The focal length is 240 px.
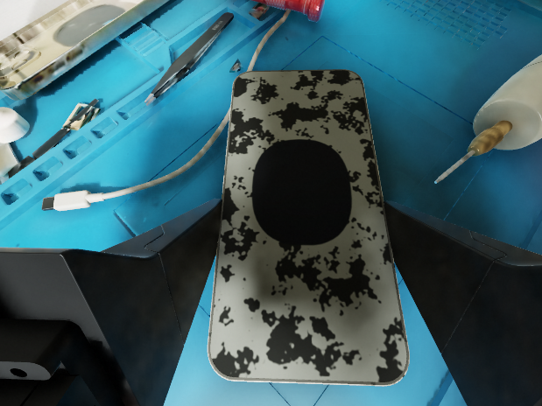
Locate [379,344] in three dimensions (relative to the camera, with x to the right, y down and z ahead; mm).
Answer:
(38, 50, 84)

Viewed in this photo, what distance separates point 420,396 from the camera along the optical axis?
0.100m

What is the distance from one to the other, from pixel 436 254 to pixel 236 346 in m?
0.074

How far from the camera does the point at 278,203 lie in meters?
0.105

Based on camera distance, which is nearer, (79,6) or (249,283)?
(249,283)

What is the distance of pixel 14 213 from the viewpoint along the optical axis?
12.4 cm

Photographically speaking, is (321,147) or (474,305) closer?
(474,305)

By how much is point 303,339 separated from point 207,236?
0.166 ft

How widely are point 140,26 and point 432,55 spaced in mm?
212

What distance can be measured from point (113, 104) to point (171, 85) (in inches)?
1.63

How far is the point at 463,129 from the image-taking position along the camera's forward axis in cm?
14.7

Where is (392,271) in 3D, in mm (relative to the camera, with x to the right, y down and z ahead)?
(47, 27, 93)

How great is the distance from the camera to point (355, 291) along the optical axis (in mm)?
91

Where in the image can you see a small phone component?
[76,124]

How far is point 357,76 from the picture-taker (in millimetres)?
131

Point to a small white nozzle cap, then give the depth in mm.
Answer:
[1,128], 133 mm

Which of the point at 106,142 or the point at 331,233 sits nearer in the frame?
the point at 331,233

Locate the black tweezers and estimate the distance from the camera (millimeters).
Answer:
[201,45], 162 millimeters

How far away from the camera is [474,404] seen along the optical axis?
63 mm

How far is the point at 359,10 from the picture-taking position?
0.184 meters
